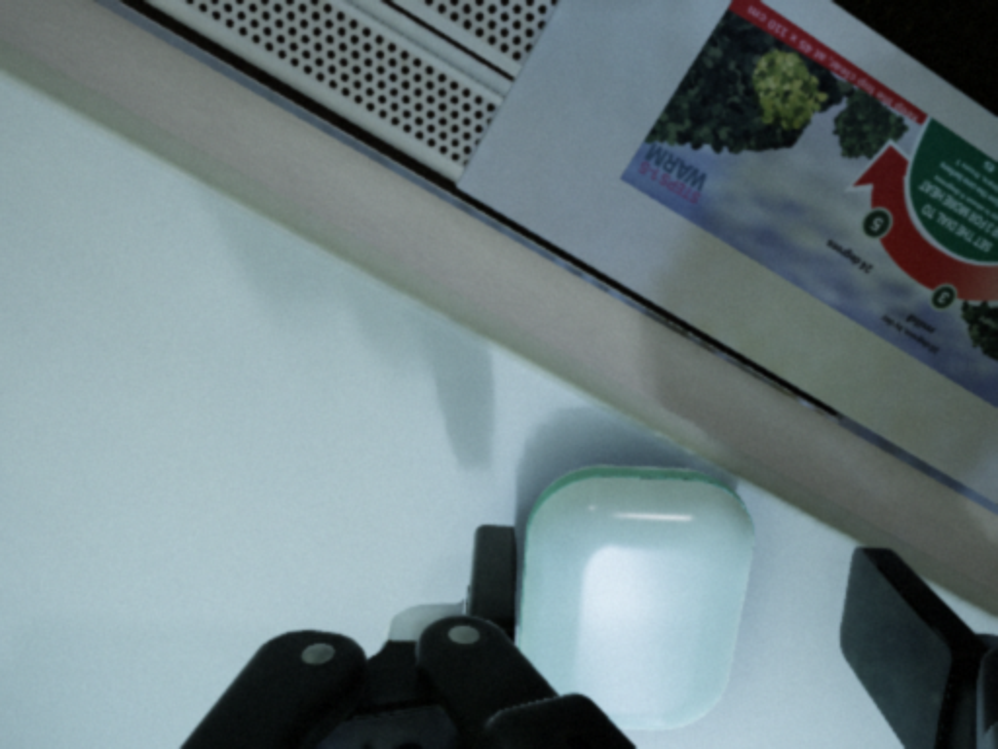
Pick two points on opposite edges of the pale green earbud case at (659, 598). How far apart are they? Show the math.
Real span ≈ 4.3 cm
Edges: (522, 589), (742, 604)
Span in the image = √((742 - 522)² + (604 - 589)²) = 221 px
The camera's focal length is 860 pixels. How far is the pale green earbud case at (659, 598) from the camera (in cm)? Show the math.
Distance from the camera = focal length × real span / span in the image = 860 × 4.3 / 221 = 16.7 cm
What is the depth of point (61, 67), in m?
0.23
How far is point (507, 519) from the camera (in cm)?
18.5
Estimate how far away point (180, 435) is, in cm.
17.8
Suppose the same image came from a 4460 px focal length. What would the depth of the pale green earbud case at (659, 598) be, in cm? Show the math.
Distance from the camera = focal length × real span / span in the image = 4460 × 4.3 / 221 = 86.8 cm
